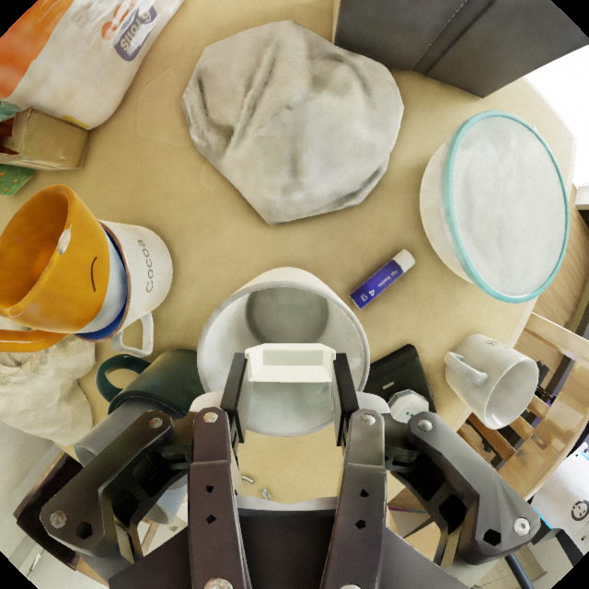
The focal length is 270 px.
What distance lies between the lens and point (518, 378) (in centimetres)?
20.6

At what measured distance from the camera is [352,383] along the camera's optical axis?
100 mm

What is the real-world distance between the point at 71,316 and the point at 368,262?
235mm

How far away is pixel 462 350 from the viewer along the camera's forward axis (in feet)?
0.792

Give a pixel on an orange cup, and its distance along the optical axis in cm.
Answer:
(64, 297), 10.4 cm

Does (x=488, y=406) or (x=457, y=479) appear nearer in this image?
(x=457, y=479)

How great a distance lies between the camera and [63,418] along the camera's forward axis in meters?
0.238

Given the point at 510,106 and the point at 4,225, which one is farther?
the point at 4,225

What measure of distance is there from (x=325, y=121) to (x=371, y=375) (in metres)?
0.229

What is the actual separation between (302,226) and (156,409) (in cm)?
19.2

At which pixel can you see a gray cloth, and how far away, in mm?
(255, 126), 175 mm

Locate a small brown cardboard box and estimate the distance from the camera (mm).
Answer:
(59, 149), 172 mm

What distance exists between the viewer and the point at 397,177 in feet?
0.737

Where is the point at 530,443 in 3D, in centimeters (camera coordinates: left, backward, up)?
(-33.2, -23.2, -20.9)

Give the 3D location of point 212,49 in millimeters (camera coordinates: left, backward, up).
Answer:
(79, -173, 235)

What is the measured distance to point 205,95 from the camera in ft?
0.623

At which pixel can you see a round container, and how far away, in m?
(431, 177), 0.177 m

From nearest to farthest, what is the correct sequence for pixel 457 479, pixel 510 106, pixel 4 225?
pixel 457 479, pixel 510 106, pixel 4 225

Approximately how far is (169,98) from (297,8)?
7.22 inches

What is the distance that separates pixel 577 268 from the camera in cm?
100.8

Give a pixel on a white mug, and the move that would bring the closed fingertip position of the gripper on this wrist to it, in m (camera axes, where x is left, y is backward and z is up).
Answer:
(504, 378), offset (-0.239, -0.101, -0.059)

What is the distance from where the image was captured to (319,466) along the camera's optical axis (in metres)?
0.286
